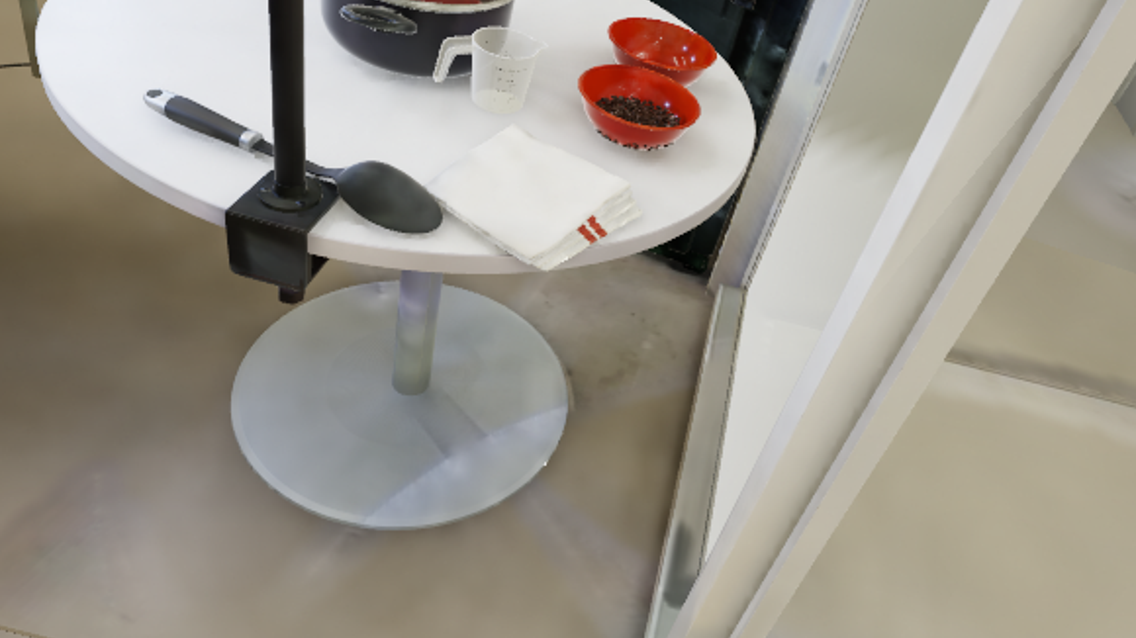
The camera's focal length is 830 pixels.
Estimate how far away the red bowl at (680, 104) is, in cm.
104.1
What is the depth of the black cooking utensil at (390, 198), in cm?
86.4
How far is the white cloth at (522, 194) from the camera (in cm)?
90.5
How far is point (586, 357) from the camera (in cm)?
177.9
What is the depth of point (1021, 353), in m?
2.21
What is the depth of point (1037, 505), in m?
1.79
